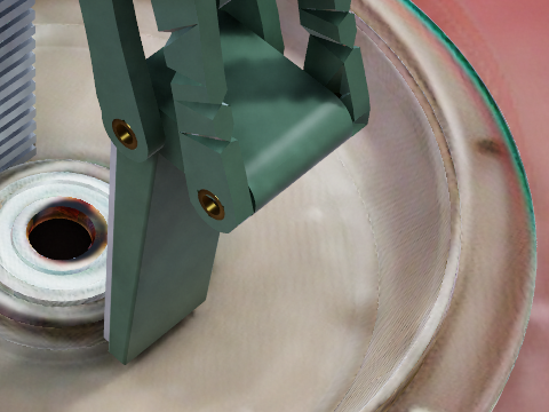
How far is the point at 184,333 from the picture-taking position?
40.6cm

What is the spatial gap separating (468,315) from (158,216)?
6.7 cm

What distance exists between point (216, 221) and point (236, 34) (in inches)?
1.35

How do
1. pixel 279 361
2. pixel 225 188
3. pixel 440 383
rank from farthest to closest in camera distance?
pixel 279 361
pixel 440 383
pixel 225 188

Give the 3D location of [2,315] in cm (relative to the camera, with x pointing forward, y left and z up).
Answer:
(39.5, 5.3, -2.1)

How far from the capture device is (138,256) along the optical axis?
364 mm

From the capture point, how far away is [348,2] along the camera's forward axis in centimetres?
32.3

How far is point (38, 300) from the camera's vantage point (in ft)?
1.300

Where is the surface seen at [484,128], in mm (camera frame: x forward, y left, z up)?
(415, -43, 16)

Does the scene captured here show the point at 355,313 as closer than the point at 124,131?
No

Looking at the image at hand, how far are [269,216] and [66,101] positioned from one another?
0.053 meters

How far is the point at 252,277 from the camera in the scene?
41.6 centimetres

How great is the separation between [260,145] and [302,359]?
0.090 m

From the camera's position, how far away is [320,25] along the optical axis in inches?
12.84

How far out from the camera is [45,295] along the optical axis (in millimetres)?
396

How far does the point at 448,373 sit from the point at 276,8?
0.268 feet

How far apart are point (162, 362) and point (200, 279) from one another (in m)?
0.019

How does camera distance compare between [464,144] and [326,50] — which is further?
[464,144]

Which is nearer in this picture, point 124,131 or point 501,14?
point 124,131

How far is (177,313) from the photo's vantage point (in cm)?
39.9

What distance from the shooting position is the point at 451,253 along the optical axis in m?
0.390

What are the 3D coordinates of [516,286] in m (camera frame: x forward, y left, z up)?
(0.391, -0.047, -0.016)

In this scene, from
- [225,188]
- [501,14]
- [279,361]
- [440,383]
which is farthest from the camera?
[501,14]
